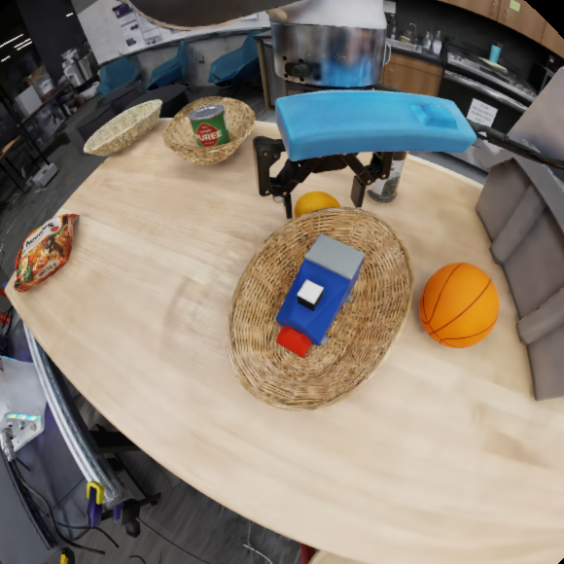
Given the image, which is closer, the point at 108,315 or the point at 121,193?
the point at 108,315

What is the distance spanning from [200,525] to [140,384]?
1.211 m

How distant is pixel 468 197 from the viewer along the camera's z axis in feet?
1.219

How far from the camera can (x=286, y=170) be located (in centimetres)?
26.6

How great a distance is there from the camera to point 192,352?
0.284 m

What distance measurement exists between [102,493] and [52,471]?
16.7 centimetres

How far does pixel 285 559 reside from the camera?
2.529 ft

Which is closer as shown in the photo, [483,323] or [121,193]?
[483,323]

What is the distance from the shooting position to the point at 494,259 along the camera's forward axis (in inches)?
11.96

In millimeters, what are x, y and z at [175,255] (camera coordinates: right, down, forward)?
(-146, -38, 352)

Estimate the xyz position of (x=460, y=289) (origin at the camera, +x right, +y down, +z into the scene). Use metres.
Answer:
(0.164, 0.004, 0.211)

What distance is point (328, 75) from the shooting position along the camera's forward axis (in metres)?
0.147

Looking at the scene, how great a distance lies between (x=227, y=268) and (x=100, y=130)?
2.000ft

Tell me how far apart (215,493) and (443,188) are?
0.532m

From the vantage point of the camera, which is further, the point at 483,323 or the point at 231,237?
the point at 231,237

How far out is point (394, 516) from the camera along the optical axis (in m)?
0.180

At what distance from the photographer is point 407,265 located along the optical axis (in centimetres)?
25.1
